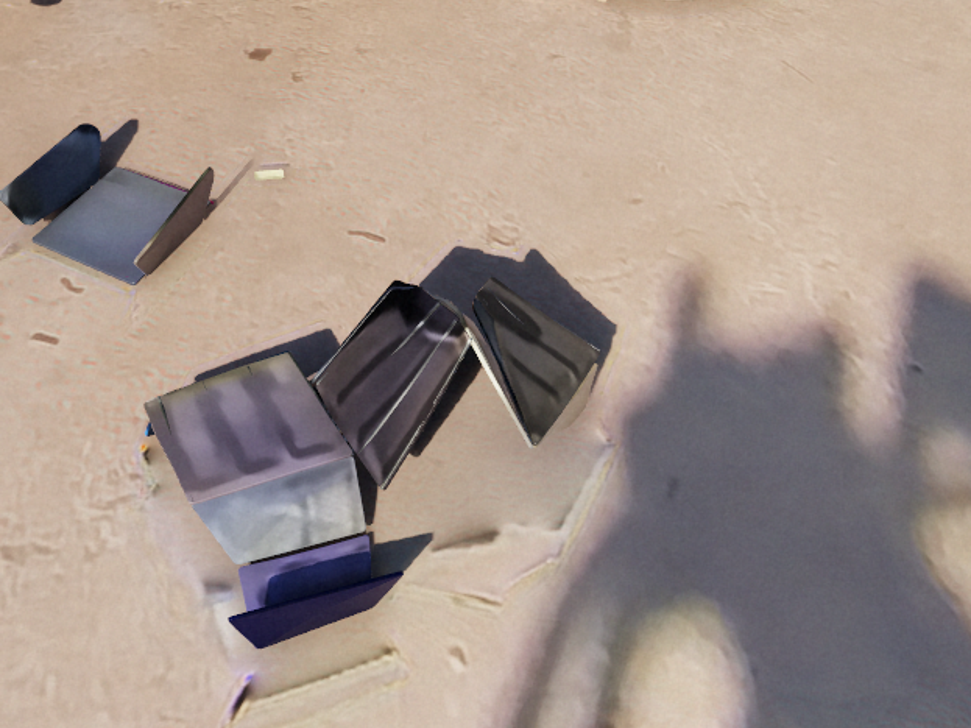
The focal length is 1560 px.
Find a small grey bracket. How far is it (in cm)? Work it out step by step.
Position in the image: (111, 219)
Edges: (29, 165), (191, 234)
Apparent size = sqrt((191 - 29)**2 + (234 - 165)**2) = 176 px
True size ~ 8.6 cm
Depth = focal length * true size / apparent size = 1560 * 8.6 / 176 = 76.2 cm
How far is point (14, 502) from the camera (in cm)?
68.6
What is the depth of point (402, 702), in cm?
62.9
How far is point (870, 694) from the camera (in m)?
0.643
